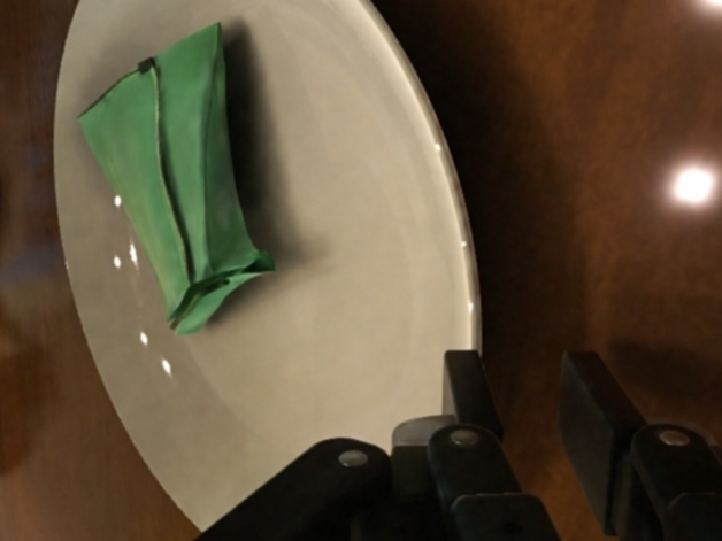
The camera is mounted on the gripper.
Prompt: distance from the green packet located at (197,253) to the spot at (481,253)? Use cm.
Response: Estimated: 9.1 cm.

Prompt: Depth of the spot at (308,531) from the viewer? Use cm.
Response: It's roughly 10.3 cm from the lens.

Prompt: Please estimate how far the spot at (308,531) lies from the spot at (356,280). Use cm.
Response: It comes to 14.0 cm.

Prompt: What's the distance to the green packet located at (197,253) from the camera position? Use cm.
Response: Close to 24.4 cm.

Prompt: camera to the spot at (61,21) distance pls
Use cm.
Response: 35.2 cm, roughly.

